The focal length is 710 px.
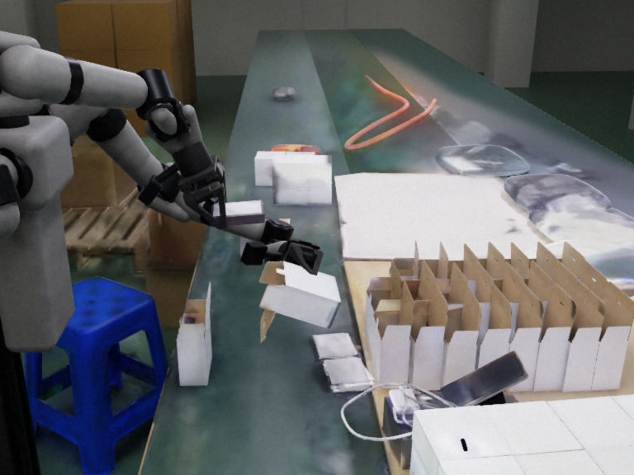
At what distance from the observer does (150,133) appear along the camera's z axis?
3.655ft

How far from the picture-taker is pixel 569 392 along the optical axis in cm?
133.4

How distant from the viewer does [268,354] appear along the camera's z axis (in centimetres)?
146.5

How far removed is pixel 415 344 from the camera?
1.29 metres

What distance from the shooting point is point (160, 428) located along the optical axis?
1228 mm

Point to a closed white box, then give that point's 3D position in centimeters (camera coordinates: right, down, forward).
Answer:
[296, 170], at (-6.6, -21.9, 230.6)

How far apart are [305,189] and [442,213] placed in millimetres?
443

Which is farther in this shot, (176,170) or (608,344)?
(608,344)

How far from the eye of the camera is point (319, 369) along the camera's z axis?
4.633ft

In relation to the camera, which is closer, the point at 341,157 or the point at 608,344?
the point at 608,344

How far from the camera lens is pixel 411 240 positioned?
2043mm

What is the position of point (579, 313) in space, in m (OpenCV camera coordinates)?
(0.495, 0.144, 1.370)

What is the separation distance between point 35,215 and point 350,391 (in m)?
0.65

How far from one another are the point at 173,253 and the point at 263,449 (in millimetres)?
1952

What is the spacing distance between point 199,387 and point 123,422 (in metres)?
1.10

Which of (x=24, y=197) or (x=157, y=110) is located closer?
(x=157, y=110)

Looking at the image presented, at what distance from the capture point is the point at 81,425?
223.5 centimetres

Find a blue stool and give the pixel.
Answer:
[104,329]

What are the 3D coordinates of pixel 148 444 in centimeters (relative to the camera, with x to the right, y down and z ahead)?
(-28.5, 35.1, 118.5)
